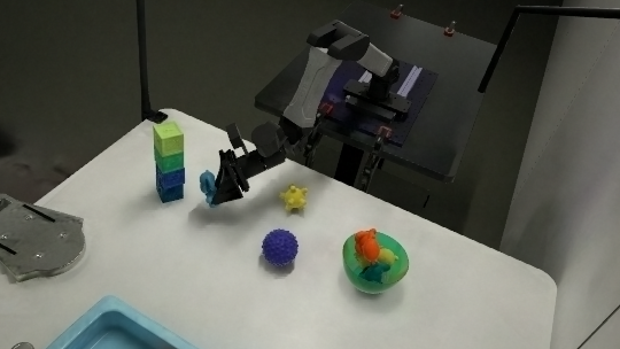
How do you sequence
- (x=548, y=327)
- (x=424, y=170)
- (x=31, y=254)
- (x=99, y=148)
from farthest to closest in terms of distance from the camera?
(x=99, y=148)
(x=424, y=170)
(x=548, y=327)
(x=31, y=254)

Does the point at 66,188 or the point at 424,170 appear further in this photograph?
the point at 424,170

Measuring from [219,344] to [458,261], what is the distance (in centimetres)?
63.5

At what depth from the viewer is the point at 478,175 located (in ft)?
9.22

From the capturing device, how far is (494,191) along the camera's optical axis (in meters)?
2.73

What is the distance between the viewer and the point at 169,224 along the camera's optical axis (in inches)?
49.29

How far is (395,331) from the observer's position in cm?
113.8

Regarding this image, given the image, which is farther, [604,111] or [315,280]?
[604,111]

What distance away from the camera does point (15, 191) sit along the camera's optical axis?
2197mm

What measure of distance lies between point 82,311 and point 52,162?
153.5cm

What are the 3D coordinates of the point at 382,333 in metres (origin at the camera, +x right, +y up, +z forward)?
(0.158, -0.344, 1.129)

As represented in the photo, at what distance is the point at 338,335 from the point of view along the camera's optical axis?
110.6cm

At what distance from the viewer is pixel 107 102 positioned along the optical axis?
2747 millimetres

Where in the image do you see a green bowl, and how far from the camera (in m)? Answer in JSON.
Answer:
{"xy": [361, 282], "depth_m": 1.139}

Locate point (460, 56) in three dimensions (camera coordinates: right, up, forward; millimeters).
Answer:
(550, 429, 1913)

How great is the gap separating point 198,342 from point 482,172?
7.087 ft

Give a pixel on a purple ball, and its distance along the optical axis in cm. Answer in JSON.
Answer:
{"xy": [279, 250], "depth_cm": 116.4}

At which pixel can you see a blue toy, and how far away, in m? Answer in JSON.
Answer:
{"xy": [210, 189], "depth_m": 1.225}

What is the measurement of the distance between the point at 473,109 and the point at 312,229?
0.70 metres

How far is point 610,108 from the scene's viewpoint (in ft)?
5.20

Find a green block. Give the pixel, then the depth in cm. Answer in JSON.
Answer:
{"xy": [170, 160], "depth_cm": 121.0}
